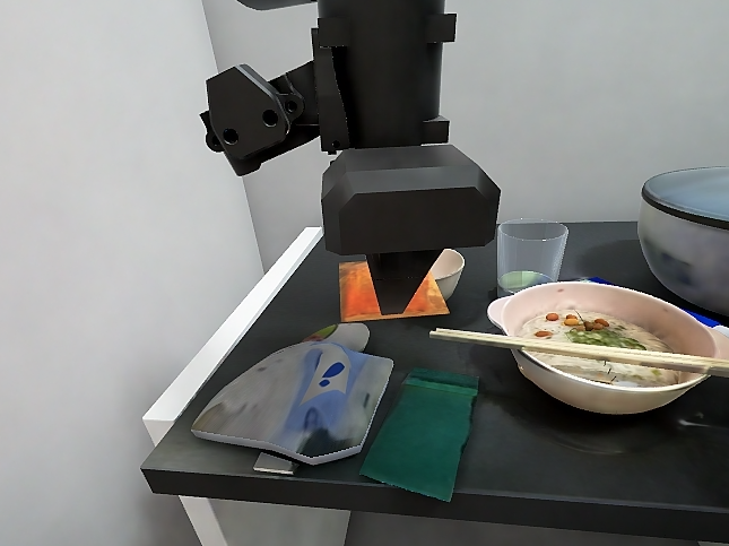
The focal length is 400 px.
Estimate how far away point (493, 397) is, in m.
0.349
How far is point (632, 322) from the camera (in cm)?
37.9
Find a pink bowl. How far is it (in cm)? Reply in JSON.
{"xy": [667, 321], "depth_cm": 35.3}
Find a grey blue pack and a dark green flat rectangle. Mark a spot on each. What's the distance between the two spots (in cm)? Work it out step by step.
Grey blue pack: pixel (326, 413), depth ≈ 29.0 cm
Dark green flat rectangle: pixel (430, 461), depth ≈ 29.2 cm
Offset across the image ≈ 8.4 cm
Depth offset = 29.2 − 29.0 = 0.2 cm
Total distance = √(offset across the image² + depth offset²) = √(8.4² + 0.2²) = 8.4 cm
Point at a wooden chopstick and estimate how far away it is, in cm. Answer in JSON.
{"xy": [657, 361], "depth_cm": 28.2}
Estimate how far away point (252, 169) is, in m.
0.188
